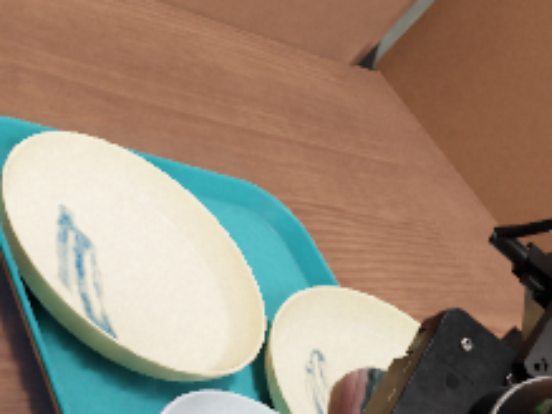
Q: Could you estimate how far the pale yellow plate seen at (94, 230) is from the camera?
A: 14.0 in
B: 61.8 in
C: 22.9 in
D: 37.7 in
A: C
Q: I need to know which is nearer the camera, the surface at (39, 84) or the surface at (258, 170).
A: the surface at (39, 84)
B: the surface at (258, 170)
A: A
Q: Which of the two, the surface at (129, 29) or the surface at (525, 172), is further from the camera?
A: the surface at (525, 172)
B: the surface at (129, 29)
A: A
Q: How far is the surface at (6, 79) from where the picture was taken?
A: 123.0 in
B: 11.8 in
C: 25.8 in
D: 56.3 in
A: C
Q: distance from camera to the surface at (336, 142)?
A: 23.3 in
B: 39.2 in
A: B
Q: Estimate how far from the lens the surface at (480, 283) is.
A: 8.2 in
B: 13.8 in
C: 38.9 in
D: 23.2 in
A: C
